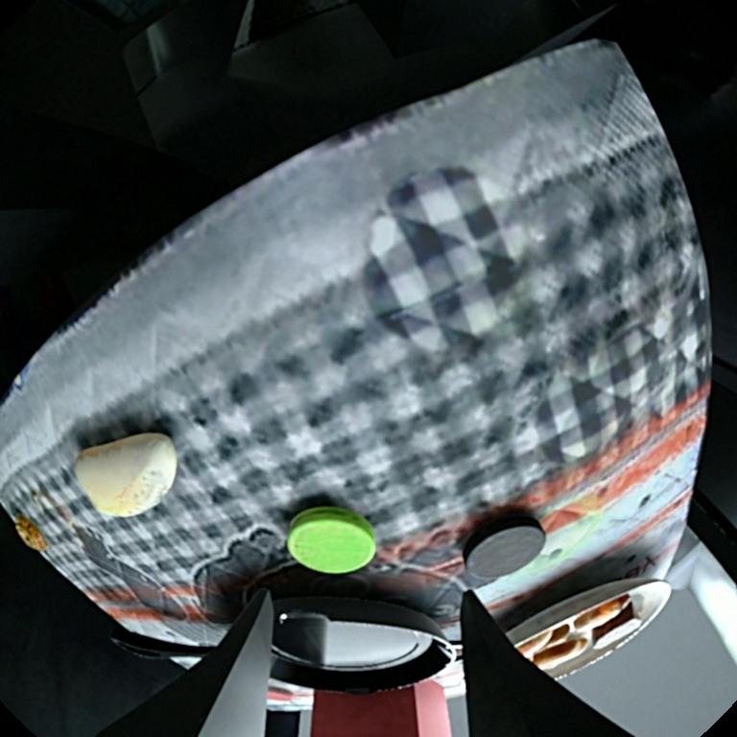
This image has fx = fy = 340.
camera-to-cream colored wedge @ (x=116, y=478) distance: 11.6 cm.
sensor-to-black frying pan @ (x=347, y=659) distance: 19.3 cm.
larger camera distance the green round disc @ (x=320, y=538) or the golden brown round pastry @ (x=40, y=539): The golden brown round pastry.
nearer the camera, the spot at (x=338, y=349) or the dark round disc @ (x=505, y=535): The spot at (x=338, y=349).
the spot at (x=315, y=515) vs the spot at (x=576, y=541) farther: The spot at (x=576, y=541).
